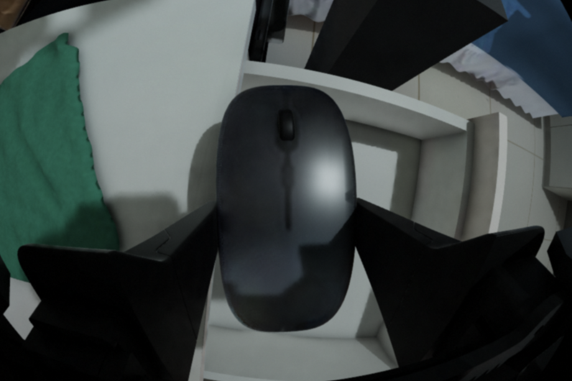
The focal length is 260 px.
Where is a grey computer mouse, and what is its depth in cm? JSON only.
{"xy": [262, 201], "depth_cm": 9.6}
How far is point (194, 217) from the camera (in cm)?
8.8
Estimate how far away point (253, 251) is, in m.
0.10
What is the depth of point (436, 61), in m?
0.27
